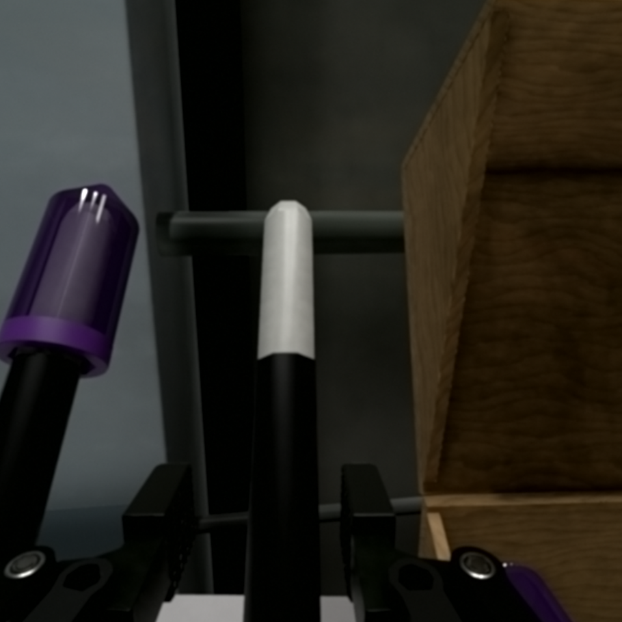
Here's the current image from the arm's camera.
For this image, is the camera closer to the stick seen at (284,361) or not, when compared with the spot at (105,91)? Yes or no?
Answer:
Yes.
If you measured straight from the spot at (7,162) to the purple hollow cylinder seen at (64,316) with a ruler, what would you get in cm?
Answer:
29.1
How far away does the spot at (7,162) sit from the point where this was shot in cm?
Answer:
31.7
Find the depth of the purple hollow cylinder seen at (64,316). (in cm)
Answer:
10.9
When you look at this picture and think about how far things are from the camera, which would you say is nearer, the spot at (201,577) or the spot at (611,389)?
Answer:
spot at (611,389)
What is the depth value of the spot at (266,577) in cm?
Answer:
8.3
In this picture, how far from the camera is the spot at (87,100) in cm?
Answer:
31.6
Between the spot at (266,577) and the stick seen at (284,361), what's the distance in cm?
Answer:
4.7
